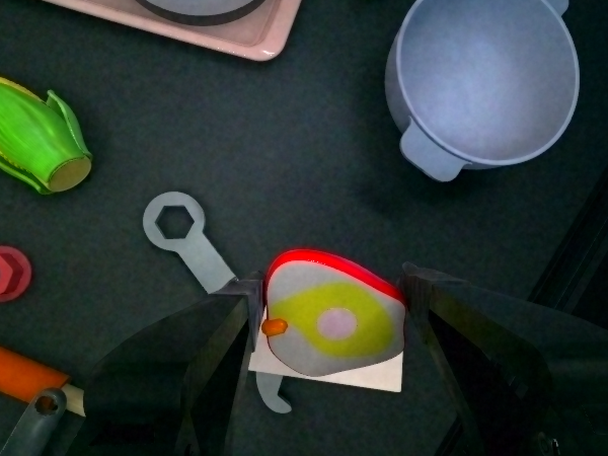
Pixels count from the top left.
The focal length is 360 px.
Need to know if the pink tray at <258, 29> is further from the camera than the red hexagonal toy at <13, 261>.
Yes.
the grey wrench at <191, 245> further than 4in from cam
Yes.
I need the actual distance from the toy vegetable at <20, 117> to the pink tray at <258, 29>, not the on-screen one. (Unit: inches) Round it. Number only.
6
